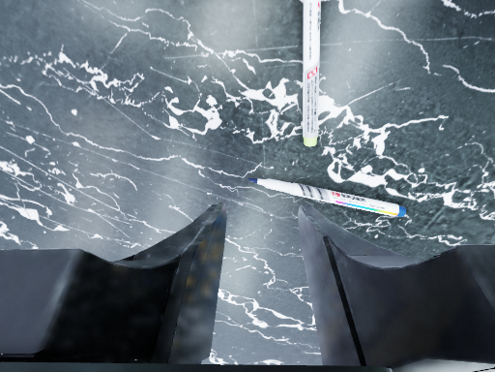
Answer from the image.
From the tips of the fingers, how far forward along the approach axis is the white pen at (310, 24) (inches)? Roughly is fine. About 4 inches
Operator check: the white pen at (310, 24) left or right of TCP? Right
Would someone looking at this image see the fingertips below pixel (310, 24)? Yes
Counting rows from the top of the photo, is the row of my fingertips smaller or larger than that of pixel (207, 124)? Larger
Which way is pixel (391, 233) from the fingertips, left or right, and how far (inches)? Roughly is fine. Right by 5 inches
